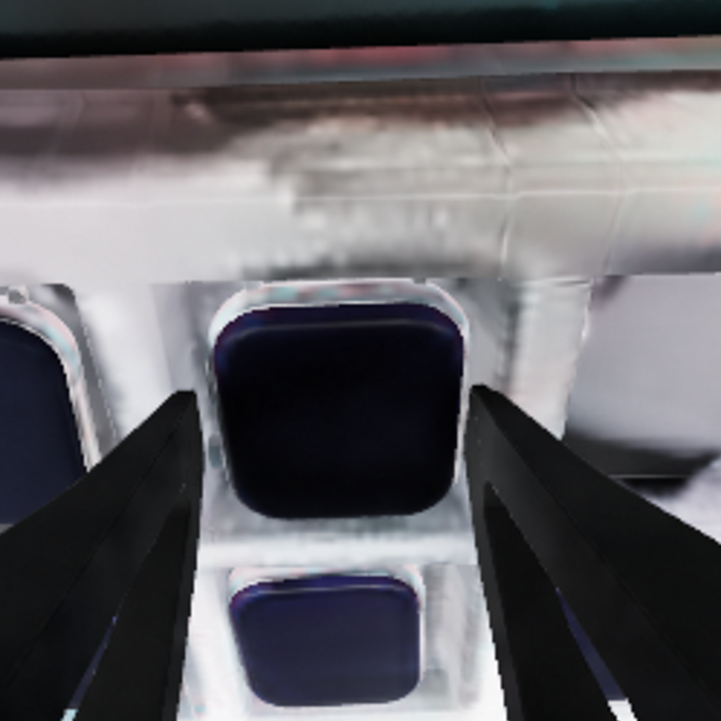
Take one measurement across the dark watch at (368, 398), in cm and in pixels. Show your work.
Actual size ≈ 3.8 cm
Opposite edges: (211, 402), (466, 396)
Size in pixels = √((466 − 211)² + (402 − 396)²) = 255 px
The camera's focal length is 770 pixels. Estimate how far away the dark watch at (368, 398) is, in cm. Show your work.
Depth = focal length × actual size / size in pixels = 770 × 3.8 / 255 = 11.5 cm
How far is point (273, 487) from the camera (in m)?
0.122
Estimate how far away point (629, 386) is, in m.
0.120
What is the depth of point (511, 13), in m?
0.130
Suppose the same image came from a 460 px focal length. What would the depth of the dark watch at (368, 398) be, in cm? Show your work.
Depth = focal length × actual size / size in pixels = 460 × 3.8 / 255 = 6.9 cm
